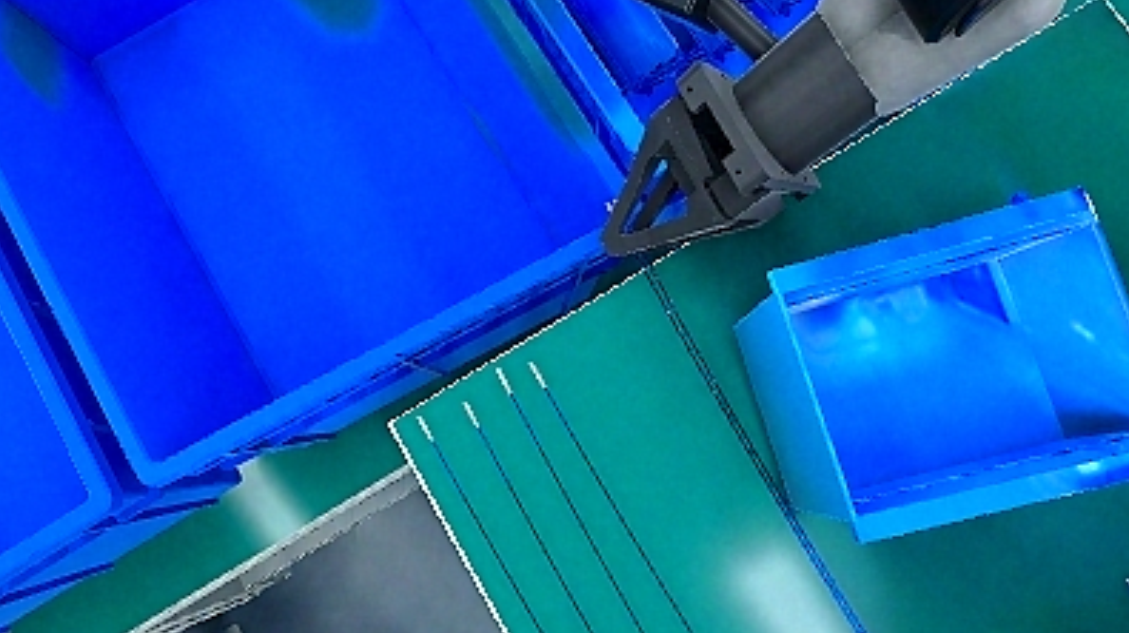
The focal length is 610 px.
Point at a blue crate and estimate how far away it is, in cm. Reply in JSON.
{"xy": [212, 72], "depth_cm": 71.6}
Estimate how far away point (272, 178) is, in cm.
69.9
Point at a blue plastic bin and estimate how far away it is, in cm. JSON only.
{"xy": [882, 409], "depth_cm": 35.1}
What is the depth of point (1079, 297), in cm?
32.4
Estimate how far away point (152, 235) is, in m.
0.632
